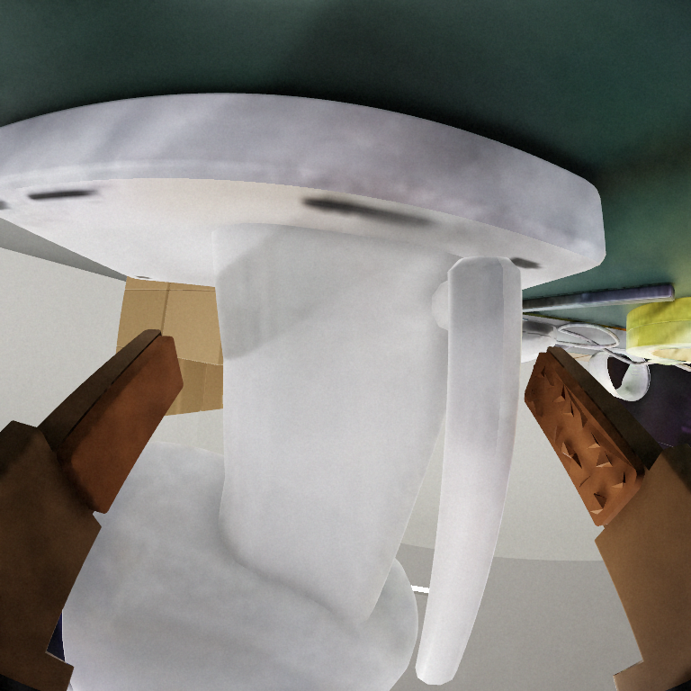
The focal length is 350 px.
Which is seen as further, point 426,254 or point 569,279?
point 569,279

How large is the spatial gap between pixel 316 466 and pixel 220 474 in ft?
0.125

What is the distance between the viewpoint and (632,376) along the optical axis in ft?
0.916

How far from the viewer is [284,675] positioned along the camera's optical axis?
47 mm

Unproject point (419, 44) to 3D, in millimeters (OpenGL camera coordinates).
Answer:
(10, 40, -33)

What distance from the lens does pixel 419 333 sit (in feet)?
0.210

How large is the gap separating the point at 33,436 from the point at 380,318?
0.058 meters

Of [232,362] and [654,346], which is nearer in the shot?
[232,362]

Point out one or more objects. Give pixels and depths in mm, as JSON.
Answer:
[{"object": "light grey cord", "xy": [603, 347], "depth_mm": 208}]

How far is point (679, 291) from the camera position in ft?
0.303

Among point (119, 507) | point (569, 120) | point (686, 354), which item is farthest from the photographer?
point (686, 354)

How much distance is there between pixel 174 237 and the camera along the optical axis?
0.071m

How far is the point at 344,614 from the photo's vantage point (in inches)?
2.43

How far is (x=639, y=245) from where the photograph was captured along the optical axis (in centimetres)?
7.1

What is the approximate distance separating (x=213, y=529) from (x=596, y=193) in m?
0.106

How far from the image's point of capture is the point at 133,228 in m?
0.064

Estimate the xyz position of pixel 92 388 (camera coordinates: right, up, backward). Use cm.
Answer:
(-4.0, -0.7, -4.4)

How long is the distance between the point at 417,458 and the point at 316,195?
0.173 feet
